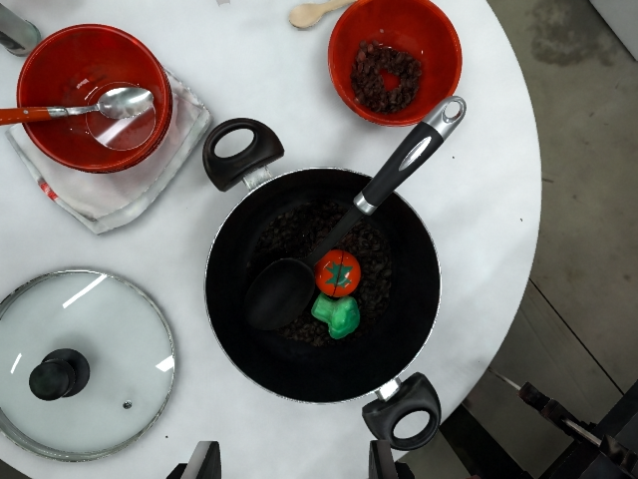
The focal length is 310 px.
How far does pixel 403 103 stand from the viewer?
0.42 metres

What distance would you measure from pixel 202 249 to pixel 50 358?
0.21 metres

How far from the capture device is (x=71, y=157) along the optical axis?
35.5 centimetres

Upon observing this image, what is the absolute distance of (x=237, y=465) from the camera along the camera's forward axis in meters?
0.42

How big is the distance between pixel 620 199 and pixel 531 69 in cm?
60.6

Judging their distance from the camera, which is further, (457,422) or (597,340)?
(597,340)

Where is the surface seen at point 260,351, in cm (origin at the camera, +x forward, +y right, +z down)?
(38.2, -7.1, 13.7)

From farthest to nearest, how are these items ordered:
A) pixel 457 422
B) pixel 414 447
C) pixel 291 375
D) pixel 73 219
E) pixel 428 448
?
pixel 428 448 → pixel 457 422 → pixel 73 219 → pixel 291 375 → pixel 414 447

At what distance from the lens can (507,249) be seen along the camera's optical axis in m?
0.44

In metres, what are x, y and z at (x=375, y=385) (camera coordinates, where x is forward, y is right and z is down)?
(0.327, 0.059, 0.153)

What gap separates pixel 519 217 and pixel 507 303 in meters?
0.12

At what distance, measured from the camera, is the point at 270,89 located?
1.380ft

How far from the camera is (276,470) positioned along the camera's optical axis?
423 millimetres

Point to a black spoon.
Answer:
[298, 280]

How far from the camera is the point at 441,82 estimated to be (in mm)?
397

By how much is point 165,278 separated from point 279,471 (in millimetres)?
302

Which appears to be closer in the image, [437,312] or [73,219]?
[437,312]

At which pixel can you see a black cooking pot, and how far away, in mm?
[355, 367], 380 mm

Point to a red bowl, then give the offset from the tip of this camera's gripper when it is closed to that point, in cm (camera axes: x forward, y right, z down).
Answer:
(394, 22), offset (28.1, 10.6, -35.9)

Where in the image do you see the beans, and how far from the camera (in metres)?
[370, 296], 0.418 metres

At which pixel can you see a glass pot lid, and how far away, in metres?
[85, 357], 0.381 metres

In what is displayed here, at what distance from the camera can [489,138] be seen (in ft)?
1.43
